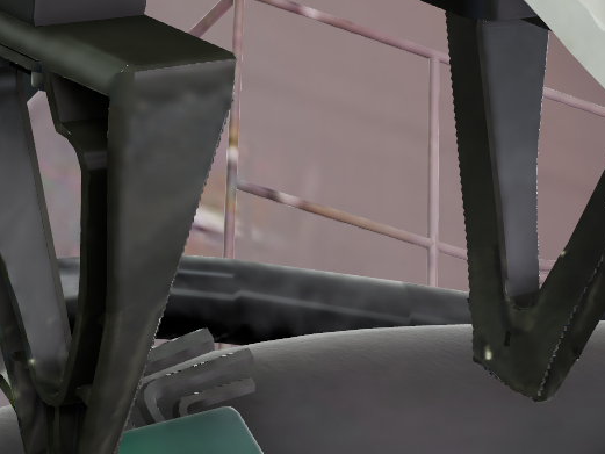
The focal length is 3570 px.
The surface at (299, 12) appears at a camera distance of 1.63 metres.
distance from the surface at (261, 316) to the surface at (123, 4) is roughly 0.34 metres
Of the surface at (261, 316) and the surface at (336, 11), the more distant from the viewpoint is the surface at (336, 11).
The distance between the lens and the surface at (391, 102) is 1.78 metres.
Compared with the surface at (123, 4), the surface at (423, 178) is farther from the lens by 1.29 metres.
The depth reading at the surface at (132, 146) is 0.46 metres.
